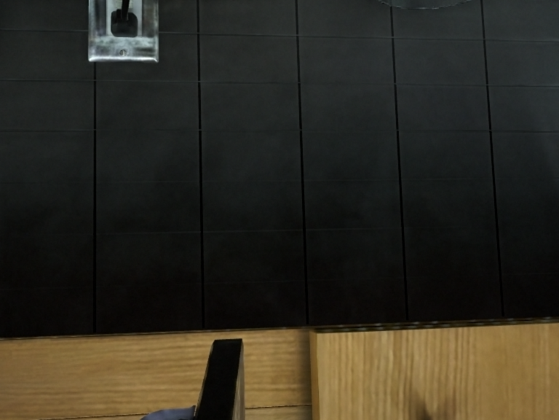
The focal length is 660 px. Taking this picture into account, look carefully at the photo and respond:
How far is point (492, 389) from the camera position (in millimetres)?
328

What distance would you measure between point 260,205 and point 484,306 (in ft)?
0.788

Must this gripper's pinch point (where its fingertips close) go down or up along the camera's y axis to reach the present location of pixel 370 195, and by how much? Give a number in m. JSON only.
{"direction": "up", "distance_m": 0.049}

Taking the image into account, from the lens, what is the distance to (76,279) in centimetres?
59.8

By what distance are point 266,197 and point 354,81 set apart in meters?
0.147

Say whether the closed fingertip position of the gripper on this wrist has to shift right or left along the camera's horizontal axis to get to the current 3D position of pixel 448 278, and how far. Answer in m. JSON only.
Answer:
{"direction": "right", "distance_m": 0.130}

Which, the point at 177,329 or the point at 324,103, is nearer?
the point at 177,329

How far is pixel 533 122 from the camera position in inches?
26.63

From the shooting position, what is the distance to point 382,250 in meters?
0.639

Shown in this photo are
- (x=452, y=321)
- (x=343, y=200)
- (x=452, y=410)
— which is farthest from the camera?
(x=343, y=200)

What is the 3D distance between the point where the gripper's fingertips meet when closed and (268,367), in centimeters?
18.1

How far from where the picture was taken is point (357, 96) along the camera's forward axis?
25.76 inches

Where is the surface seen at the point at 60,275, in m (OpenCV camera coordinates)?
(-0.198, 0.059, 0.597)

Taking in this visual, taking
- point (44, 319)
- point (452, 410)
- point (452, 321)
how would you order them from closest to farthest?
point (452, 410)
point (452, 321)
point (44, 319)

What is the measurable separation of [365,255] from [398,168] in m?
0.092

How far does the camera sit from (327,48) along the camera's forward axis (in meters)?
0.656

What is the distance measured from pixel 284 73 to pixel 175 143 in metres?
0.127

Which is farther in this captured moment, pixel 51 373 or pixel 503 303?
pixel 503 303

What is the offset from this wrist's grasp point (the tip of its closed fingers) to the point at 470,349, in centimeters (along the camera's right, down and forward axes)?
(6.1, 3.4, 16.0)

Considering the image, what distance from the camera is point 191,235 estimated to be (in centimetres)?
61.7

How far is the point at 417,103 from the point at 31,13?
15.02 inches

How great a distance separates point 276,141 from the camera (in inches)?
25.13

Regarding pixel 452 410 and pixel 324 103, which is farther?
pixel 324 103

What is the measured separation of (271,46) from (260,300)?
247 millimetres

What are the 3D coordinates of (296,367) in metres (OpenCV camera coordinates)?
(0.009, 0.081, 0.341)

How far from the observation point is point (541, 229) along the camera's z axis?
0.664 metres

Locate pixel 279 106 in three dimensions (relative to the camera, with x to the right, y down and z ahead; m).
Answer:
(0.000, -0.101, 0.643)
